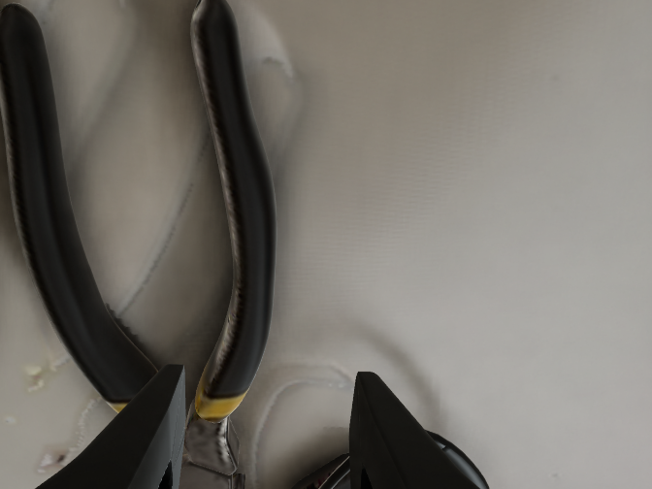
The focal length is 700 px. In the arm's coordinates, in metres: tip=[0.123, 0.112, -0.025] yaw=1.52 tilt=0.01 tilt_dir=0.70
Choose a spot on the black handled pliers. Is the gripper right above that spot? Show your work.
Black handled pliers: at (239, 131)
Going straight down, the gripper lands at: (271, 287)
Offset right in the picture ~ -0.008 m
Offset up in the picture ~ 0.035 m
Picture right, in the arm's axes = (cos(yaw), sin(yaw)) = (cos(1.52), sin(1.52)) = (0.051, 0.999)
Picture up, in the arm's axes = (-sin(yaw), cos(yaw)) = (-0.999, 0.051)
Move = offset right * picture right + offset up * picture up = -0.008 * (0.051, 0.999) + 0.035 * (-0.999, 0.051) = (-0.035, -0.006) m
Target = tip + move = (0.123, 0.112) + (-0.035, -0.006) = (0.088, 0.106) m
Length of the move = sqrt((-0.035)**2 + (-0.006)**2) = 0.036 m
Lined up (within 0.02 m)? 0.036 >= 0.02, so no
